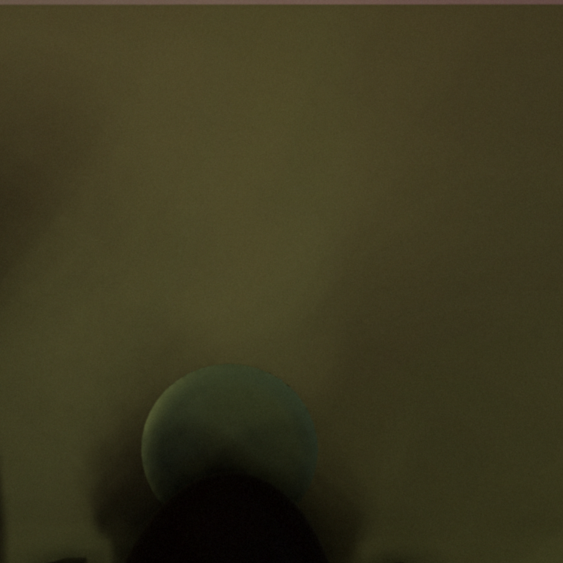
Camera-to-pixel (185, 508) range?
0.085 metres from the camera.
how far away is pixel (223, 473) from the camera in this shot
Estimated at 0.093 metres.
depth of pixel (226, 406)
I'd say 0.109 metres.
Would pixel (300, 512) be more than 0.05 metres from the camera in this shot?
yep
Is pixel (212, 449) less than 0.05 metres away from where the picture was taken?
nope
Say how much deeper pixel (162, 415) sits than pixel (307, 546).
0.023 metres behind.
